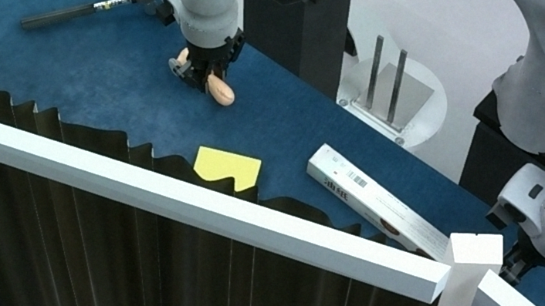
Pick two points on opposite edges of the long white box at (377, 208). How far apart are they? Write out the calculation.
Real span ~ 5.8 cm
Endpoints: (368, 221), (390, 192)
Span in pixels = sqrt((390 - 368)**2 + (221 - 192)**2) = 36 px
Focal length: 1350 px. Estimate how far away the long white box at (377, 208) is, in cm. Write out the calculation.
Distance from the camera = focal length * real span / span in pixels = 1350 * 5.8 / 36 = 217.5 cm
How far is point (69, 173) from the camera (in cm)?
97.1
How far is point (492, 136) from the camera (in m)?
2.154
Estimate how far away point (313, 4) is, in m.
2.346
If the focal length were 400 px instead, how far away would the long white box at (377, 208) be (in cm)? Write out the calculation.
Distance from the camera = focal length * real span / span in pixels = 400 * 5.8 / 36 = 64.4 cm
